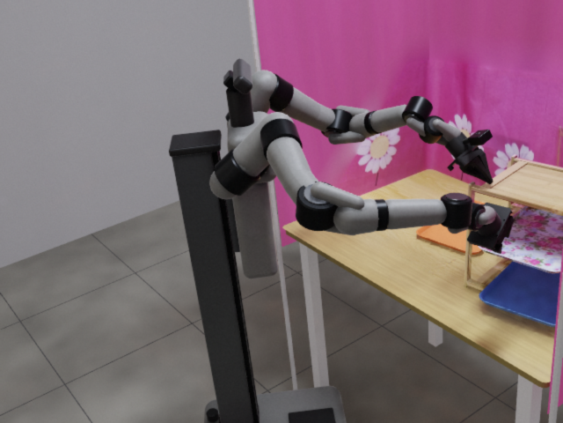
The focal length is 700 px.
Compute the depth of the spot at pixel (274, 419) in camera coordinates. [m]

In camera coordinates, the spot at pixel (274, 419) has a depth of 2.31 m.

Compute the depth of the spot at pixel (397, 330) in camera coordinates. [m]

In camera coordinates, the spot at pixel (397, 330) has a depth of 2.97 m.

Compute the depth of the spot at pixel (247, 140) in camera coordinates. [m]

In camera coordinates, the spot at pixel (247, 140) has a depth of 1.61 m.

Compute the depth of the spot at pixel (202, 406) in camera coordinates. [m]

In camera coordinates, the spot at pixel (202, 406) has a depth of 2.67 m.

